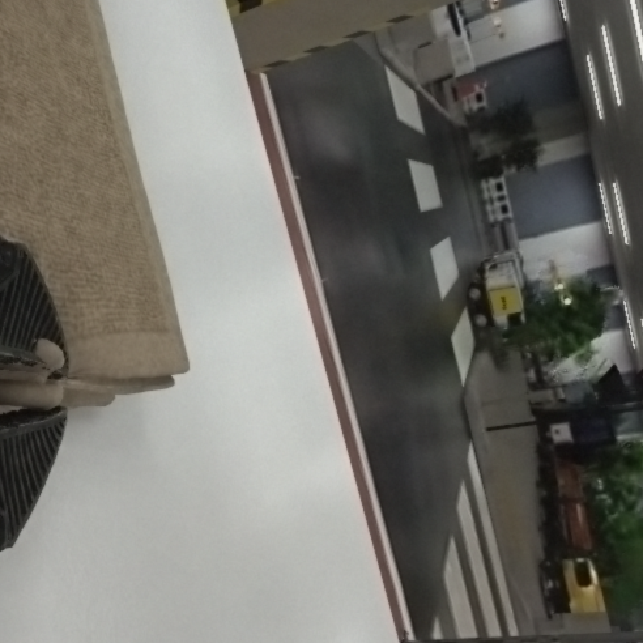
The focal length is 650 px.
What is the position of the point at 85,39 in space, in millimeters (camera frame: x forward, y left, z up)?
(275, 101, 121)

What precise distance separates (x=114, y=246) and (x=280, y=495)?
24.5 centimetres

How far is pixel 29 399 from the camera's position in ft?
0.578

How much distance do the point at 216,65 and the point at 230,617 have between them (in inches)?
14.65

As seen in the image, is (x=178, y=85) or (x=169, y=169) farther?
(x=178, y=85)

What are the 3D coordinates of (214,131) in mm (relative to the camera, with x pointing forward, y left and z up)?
(453, 75, 134)

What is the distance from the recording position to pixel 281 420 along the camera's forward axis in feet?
1.507

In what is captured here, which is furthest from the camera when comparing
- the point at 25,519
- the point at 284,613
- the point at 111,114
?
the point at 284,613

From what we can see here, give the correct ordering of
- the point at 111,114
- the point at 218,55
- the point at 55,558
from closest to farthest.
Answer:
1. the point at 55,558
2. the point at 111,114
3. the point at 218,55

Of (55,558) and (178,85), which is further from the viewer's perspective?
(178,85)

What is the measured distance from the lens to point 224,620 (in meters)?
0.344

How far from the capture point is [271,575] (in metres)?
0.401

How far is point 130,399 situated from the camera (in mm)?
308

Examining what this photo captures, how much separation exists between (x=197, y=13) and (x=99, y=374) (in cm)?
34.8

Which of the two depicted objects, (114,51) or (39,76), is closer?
(39,76)

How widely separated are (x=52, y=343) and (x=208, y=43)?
0.368m

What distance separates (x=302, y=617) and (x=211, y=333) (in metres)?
0.197

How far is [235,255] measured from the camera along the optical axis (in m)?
0.445

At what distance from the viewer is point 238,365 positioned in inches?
16.38

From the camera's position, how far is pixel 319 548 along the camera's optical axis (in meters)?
0.475

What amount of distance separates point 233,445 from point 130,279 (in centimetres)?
17.2

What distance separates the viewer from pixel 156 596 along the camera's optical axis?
0.977 feet

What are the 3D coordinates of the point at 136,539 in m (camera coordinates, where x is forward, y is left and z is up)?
(0.293, 0.083, -0.097)
